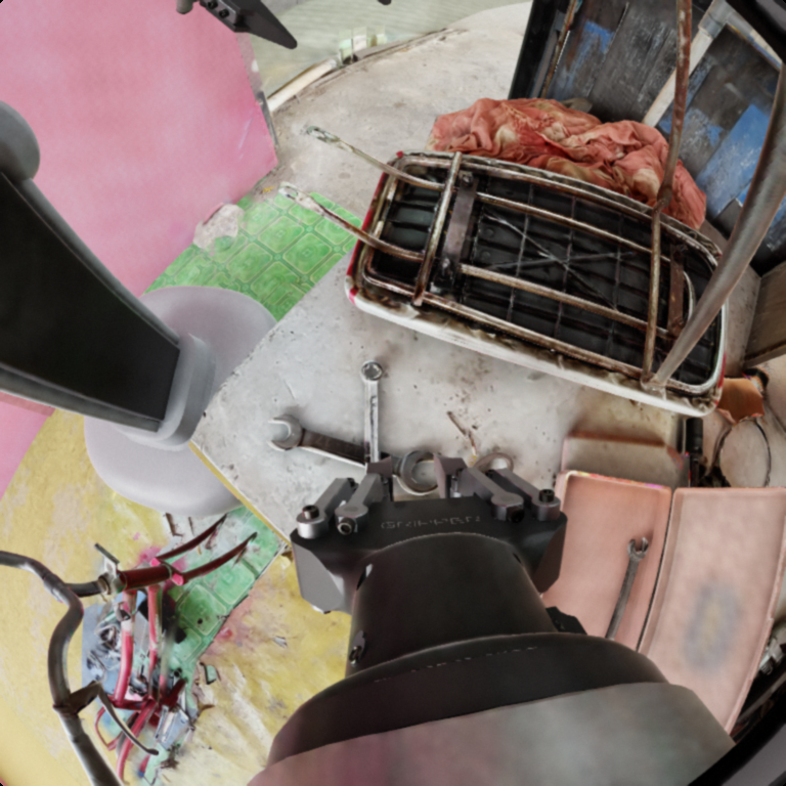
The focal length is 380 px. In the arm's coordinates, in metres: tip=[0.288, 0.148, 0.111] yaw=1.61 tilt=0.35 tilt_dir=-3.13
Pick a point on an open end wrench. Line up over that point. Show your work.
Open end wrench: pixel (309, 437)
Spot straight below the gripper: (407, 461)
Gap right in the image: about -0.075 m
Gap up in the image: about 0.022 m
Image right, in the arm's axes = (cos(yaw), sin(yaw)) = (cos(1.61), sin(1.61)) = (-0.039, 0.999)
Image up, in the arm's axes = (-sin(yaw), cos(yaw)) = (-0.999, -0.039)
Move = gap right * image right + gap up * image up = -0.075 * (-0.039, 0.999) + 0.022 * (-0.999, -0.039) = (-0.019, -0.076) m
Goal = tip + move = (0.288, 0.148) + (-0.019, -0.076) = (0.269, 0.072) m
Distance to move = sqrt((-0.019)^2 + (-0.076)^2) = 0.078 m
Lined up already (within 0.02 m)? 0.078 >= 0.02, so no
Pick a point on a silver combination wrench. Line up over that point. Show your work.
Silver combination wrench: pixel (372, 447)
Spot straight below the gripper: (407, 461)
Gap right in the image: about -0.027 m
Gap up in the image: about 0.012 m
Image right, in the arm's axes = (cos(yaw), sin(yaw)) = (cos(1.61), sin(1.61)) = (-0.039, 0.999)
Image up, in the arm's axes = (-sin(yaw), cos(yaw)) = (-0.999, -0.039)
Move = gap right * image right + gap up * image up = -0.027 * (-0.039, 0.999) + 0.012 * (-0.999, -0.039) = (-0.011, -0.027) m
Goal = tip + move = (0.288, 0.148) + (-0.011, -0.027) = (0.277, 0.121) m
Distance to move = sqrt((-0.011)^2 + (-0.027)^2) = 0.029 m
Lined up already (within 0.02 m)? 0.029 >= 0.02, so no
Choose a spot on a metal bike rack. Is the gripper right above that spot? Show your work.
Metal bike rack: pixel (496, 249)
Spot straight below the gripper: (407, 461)
Gap right in the image: about 0.080 m
Gap up in the image: about 0.159 m
Image right, in the arm's axes = (cos(yaw), sin(yaw)) = (cos(1.61), sin(1.61)) = (-0.039, 0.999)
Image up, in the arm's axes = (-sin(yaw), cos(yaw)) = (-0.999, -0.039)
Move = gap right * image right + gap up * image up = 0.080 * (-0.039, 0.999) + 0.159 * (-0.999, -0.039) = (-0.162, 0.074) m
Goal = tip + move = (0.288, 0.148) + (-0.162, 0.074) = (0.126, 0.222) m
Distance to move = sqrt((-0.162)^2 + 0.074^2) = 0.178 m
Lined up (within 0.02 m)? 0.178 >= 0.02, so no
